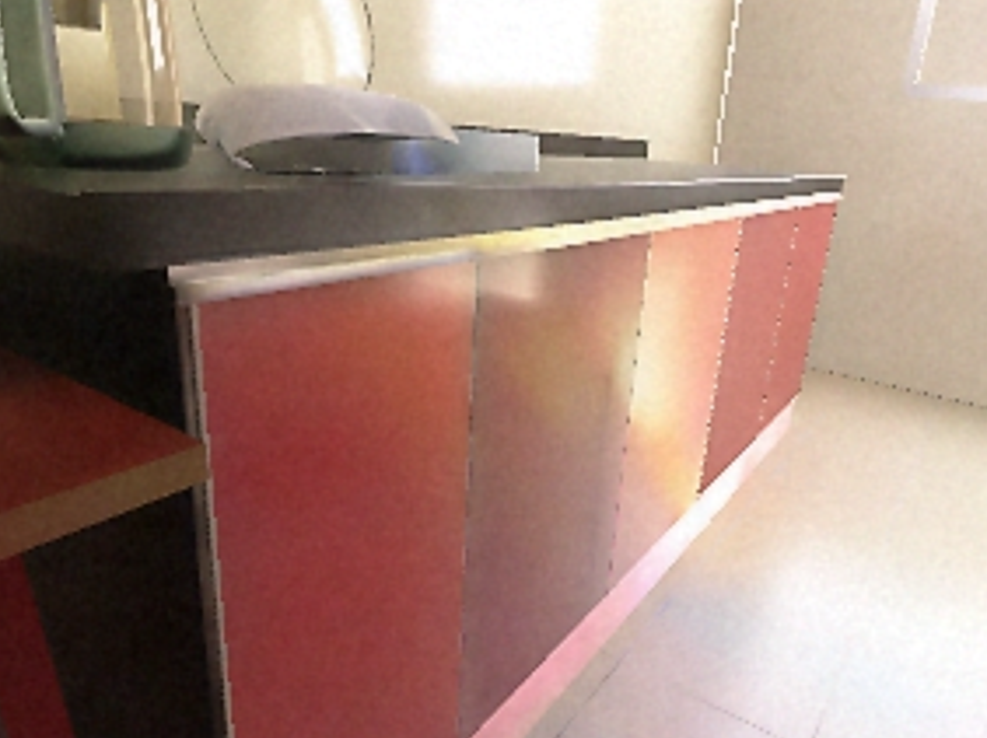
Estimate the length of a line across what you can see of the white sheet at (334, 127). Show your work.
Physical size ≈ 20.9 cm
Endpoints: (196, 127), (451, 127)
Apparent size = 451 - 196 = 255 px
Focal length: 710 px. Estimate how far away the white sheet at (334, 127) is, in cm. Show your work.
Depth = focal length * physical size / apparent size = 710 * 20.9 / 255 = 58.2 cm
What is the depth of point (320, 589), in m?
0.560
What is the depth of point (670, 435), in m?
1.201
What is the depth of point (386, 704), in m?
0.675
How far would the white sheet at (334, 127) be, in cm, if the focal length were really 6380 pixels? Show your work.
Depth = focal length * physical size / apparent size = 6380 * 20.9 / 255 = 522.9 cm
